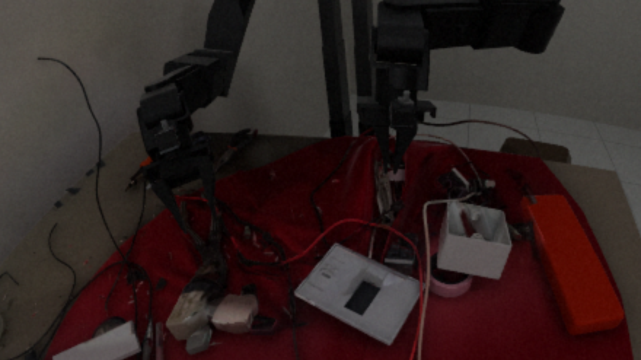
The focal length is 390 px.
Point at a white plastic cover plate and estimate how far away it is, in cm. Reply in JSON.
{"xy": [389, 314], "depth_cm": 42.4}
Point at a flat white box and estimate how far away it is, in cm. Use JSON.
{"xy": [101, 357], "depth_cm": 37.8}
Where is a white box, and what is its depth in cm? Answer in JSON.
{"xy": [481, 261], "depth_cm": 43.0}
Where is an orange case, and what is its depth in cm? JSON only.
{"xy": [590, 283], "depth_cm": 41.7}
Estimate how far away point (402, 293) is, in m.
0.443
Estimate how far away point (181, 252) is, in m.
0.541
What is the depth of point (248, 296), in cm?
44.9
